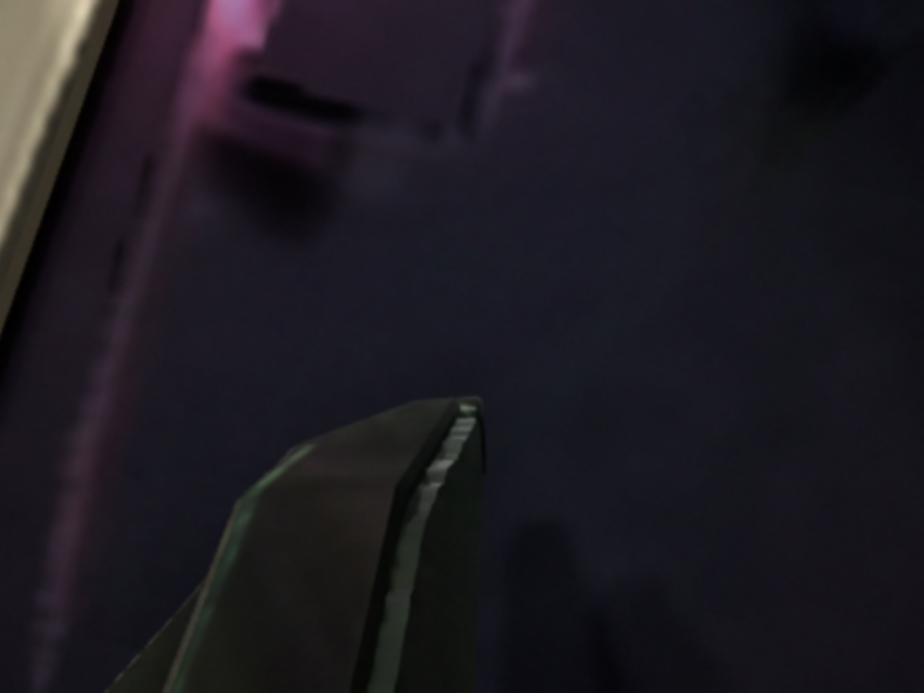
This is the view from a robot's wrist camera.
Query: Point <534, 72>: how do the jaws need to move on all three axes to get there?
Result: left: 1.7 centimetres / up: 1.7 centimetres / forward: 3.2 centimetres
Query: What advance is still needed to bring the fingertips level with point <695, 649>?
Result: 0.7 centimetres
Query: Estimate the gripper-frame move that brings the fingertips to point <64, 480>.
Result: left: 5.8 centimetres / down: 1.4 centimetres / forward: 1.5 centimetres
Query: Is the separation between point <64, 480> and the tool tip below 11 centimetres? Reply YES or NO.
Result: YES
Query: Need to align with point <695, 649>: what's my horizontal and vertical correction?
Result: left: 0.3 centimetres / down: 2.6 centimetres
